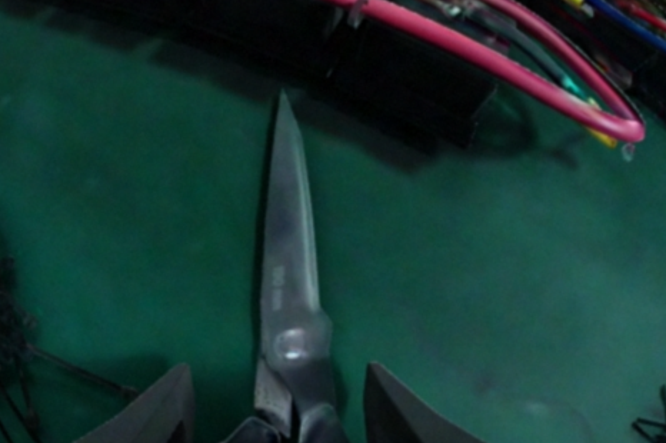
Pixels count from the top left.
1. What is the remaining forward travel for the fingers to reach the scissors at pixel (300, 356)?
Around 0.008 m forward.
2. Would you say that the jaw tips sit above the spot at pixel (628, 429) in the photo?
Yes.
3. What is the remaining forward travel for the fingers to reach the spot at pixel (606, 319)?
Around 0.016 m forward.
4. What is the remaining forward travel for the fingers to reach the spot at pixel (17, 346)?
Around 0.010 m forward.
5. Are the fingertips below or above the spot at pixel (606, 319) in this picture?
The fingertips appear below the spot at pixel (606, 319) in the picture.
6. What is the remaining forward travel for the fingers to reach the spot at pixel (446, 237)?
Around 0.032 m forward.
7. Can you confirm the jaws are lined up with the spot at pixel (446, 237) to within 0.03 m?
No
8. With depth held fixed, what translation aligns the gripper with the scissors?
Translate 0.006 m to the right and 0.002 m up.
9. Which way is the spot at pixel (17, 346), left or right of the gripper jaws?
Left, I think.
